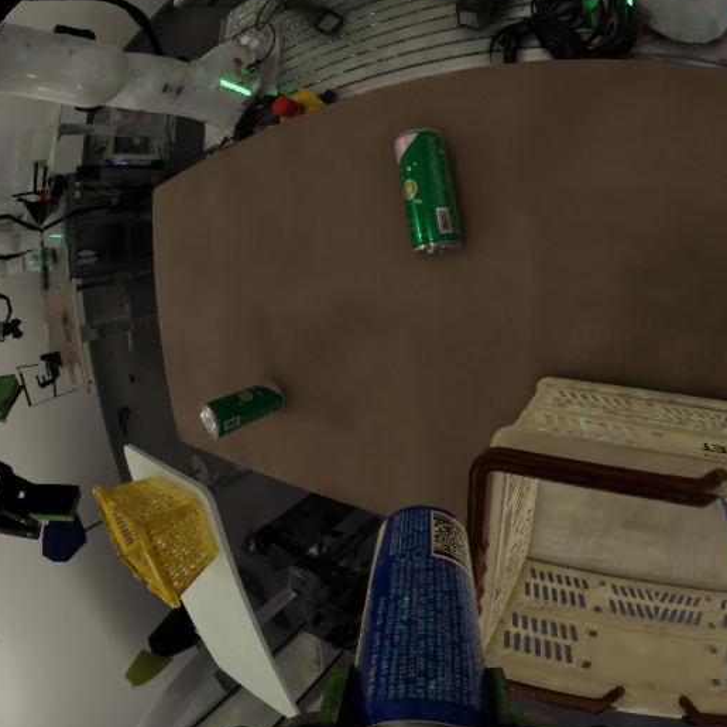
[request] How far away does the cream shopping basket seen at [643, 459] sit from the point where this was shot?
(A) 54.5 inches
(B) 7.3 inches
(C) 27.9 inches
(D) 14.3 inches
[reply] B
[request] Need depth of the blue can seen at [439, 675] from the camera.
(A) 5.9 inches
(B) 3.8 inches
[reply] B
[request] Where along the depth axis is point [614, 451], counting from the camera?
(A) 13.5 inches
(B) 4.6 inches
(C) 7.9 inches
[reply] C
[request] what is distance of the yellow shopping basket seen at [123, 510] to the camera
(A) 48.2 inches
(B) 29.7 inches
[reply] B
